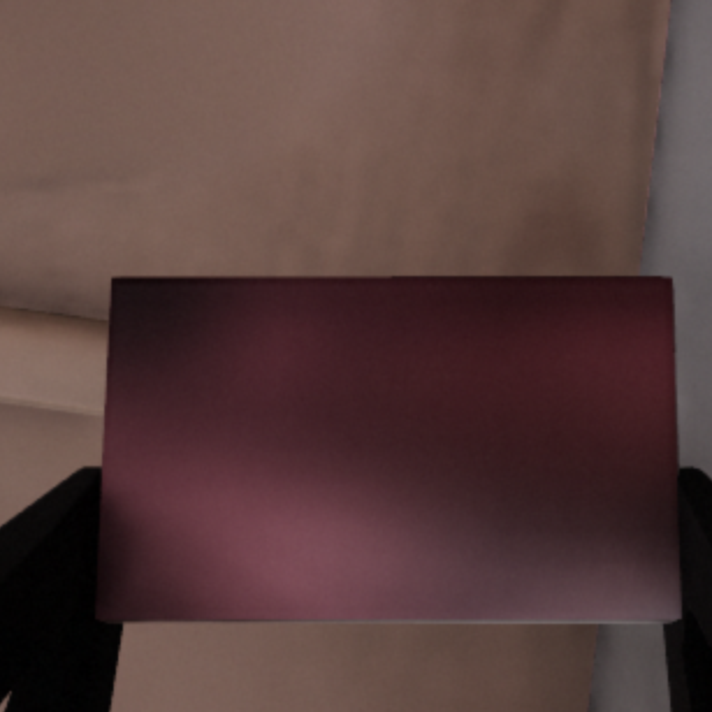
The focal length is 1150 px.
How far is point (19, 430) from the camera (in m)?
0.253
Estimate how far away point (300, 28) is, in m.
0.266
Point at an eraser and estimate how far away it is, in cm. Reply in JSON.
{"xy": [474, 462], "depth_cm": 11.4}
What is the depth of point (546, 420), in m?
0.115
